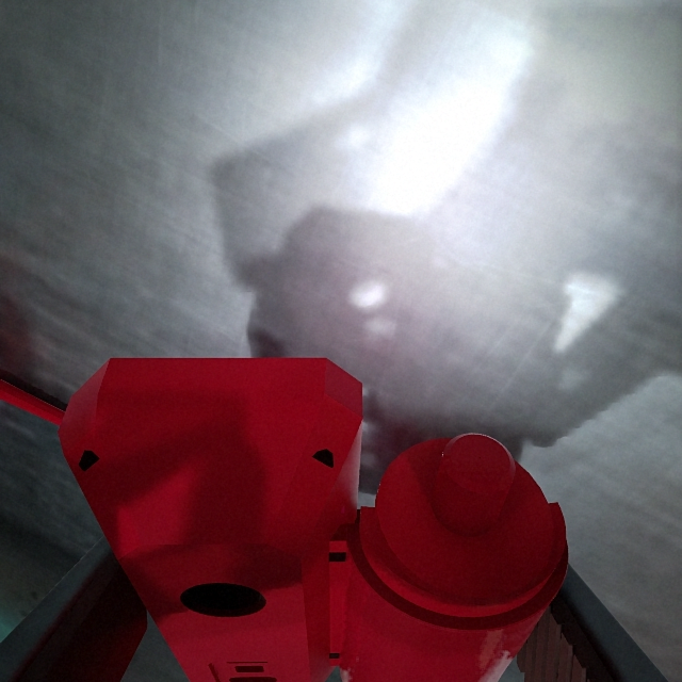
How far from the camera would you say the point at (x=81, y=644) is?
(A) 233mm
(B) 44mm
(C) 77mm
(D) 134mm
-> C
depth from camera for the point at (x=148, y=533)
(A) 63mm
(B) 44mm
-> A
Give the depth of the point at (x=601, y=681) relative to the camera.
(A) 67mm
(B) 43mm
-> A
How far into the scene is the point at (x=86, y=413), counting from the camera?
(A) 66mm
(B) 44mm
(C) 99mm
-> A
